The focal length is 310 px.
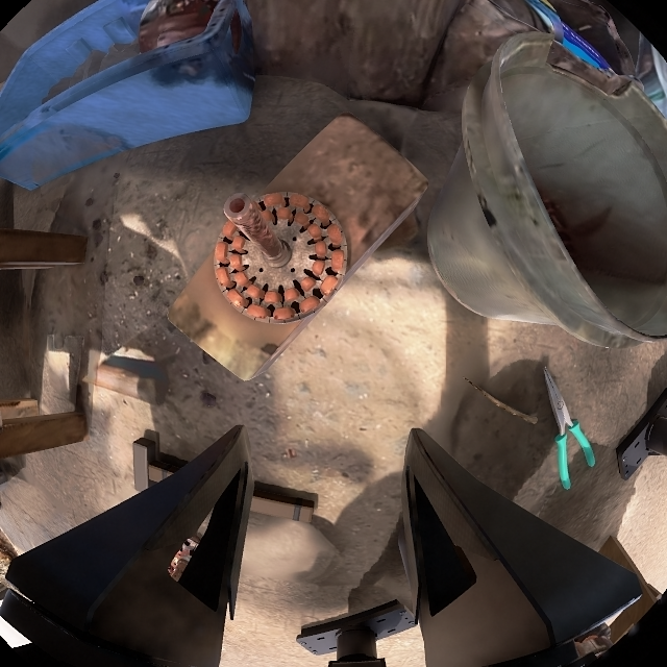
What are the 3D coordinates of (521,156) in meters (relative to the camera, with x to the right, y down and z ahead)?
(0.088, -0.083, 0.110)

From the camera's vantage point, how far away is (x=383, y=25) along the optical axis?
19.7cm

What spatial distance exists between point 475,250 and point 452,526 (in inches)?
8.16

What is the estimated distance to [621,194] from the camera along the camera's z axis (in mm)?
199

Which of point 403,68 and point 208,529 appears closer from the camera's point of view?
point 208,529

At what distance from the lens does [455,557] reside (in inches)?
2.72

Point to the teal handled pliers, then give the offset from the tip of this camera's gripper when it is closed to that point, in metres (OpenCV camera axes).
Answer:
(562, 419), offset (0.320, 0.083, 0.240)

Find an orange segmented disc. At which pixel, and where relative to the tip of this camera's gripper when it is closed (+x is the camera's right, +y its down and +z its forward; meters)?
(283, 236), offset (-0.042, -0.124, 0.171)

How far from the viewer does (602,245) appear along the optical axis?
0.802 feet

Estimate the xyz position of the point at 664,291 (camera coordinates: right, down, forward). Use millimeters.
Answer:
(278, -35, 151)

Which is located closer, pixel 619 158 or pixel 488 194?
pixel 488 194

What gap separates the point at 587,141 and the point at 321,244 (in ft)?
0.988

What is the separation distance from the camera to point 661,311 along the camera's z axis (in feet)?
0.464

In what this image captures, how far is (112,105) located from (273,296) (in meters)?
0.353

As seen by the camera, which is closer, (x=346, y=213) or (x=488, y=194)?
(x=488, y=194)

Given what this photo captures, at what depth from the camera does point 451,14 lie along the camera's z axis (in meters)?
0.193

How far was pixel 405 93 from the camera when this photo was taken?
322 millimetres

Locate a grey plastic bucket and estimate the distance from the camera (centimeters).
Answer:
(548,177), 28.3 centimeters

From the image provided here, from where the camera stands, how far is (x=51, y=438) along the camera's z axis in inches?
11.37

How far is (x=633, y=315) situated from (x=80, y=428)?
0.678m
